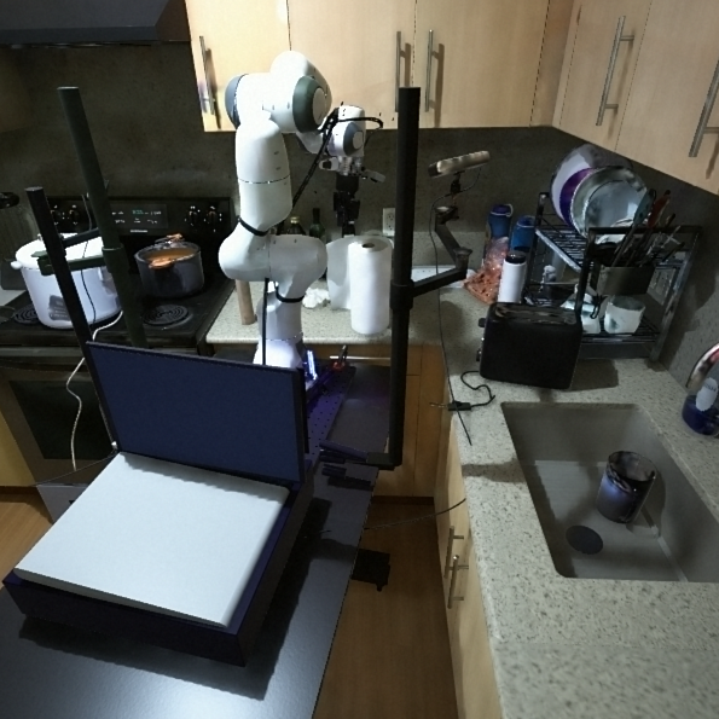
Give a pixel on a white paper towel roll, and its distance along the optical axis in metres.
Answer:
[353, 255], 1.540 metres

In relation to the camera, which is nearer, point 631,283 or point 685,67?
point 685,67

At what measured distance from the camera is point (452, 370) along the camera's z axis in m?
1.465

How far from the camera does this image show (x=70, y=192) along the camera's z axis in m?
2.031

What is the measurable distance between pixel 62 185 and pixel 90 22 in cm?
82.4

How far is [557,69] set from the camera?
59.02 inches

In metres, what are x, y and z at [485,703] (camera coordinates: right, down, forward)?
(0.259, 0.711, 1.023)

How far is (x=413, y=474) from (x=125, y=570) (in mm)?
1356

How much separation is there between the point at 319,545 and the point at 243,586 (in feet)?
0.725

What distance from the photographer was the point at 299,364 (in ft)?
4.180

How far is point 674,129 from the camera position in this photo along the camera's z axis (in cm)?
92.0

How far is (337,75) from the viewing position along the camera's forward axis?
5.000 ft

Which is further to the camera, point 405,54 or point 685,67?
point 405,54

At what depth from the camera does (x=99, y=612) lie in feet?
2.468

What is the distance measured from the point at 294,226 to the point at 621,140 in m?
1.185

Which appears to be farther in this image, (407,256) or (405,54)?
(405,54)

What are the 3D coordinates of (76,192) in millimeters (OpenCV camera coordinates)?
(-1154, -680, 2030)

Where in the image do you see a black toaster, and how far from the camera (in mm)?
[529,342], 1317 mm

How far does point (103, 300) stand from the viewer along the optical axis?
5.244 feet
